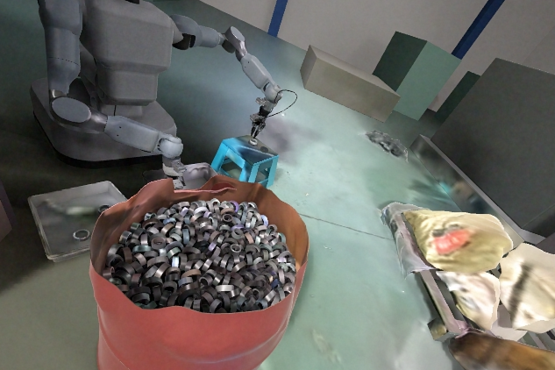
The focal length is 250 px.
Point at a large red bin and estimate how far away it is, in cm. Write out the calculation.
Location: (189, 368)
Edge pixels: (94, 295), (297, 295)
Span in the image = 297 - 94 = 203 px
Real span ≈ 41.9 cm
Distance from the camera = focal length * real span / span in the image = 250 * 41.9 / 203 = 51.6 cm
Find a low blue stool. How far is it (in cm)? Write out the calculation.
Location: (238, 151)
Edge pixels: (218, 148), (276, 167)
Span in the image = sqrt((276 - 218)^2 + (167 - 148)^2) = 61 px
Real span ≈ 39.6 cm
Distance from the camera = focal length * real span / span in the image = 250 * 39.6 / 61 = 162.3 cm
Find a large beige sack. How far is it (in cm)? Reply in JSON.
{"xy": [483, 238], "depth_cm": 153.2}
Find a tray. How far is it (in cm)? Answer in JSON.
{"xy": [81, 209], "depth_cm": 112.7}
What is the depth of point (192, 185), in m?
1.521
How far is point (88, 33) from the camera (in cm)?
91.8
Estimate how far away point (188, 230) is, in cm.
78.4
